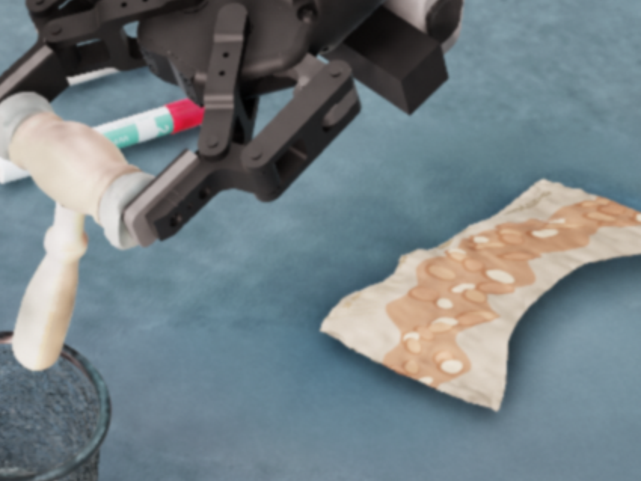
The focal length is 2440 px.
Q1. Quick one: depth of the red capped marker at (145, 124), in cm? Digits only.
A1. 132

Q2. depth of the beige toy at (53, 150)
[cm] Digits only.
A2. 96

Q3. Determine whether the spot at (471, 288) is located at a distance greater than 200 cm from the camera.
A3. No.

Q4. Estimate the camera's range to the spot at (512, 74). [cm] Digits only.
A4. 141

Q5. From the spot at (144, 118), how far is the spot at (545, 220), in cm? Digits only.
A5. 22

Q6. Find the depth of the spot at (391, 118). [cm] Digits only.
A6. 137

